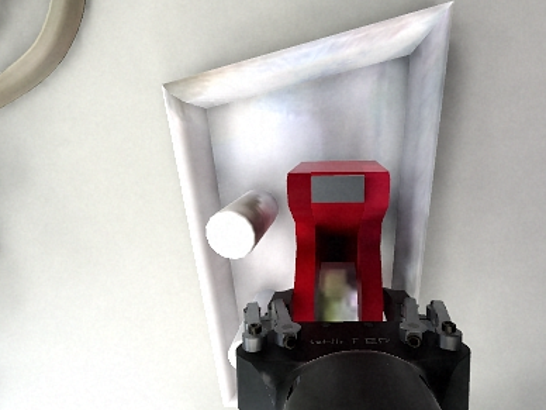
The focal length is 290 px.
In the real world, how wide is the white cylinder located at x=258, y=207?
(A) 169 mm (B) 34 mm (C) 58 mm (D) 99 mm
B
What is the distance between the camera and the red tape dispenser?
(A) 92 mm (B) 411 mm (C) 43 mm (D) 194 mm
D
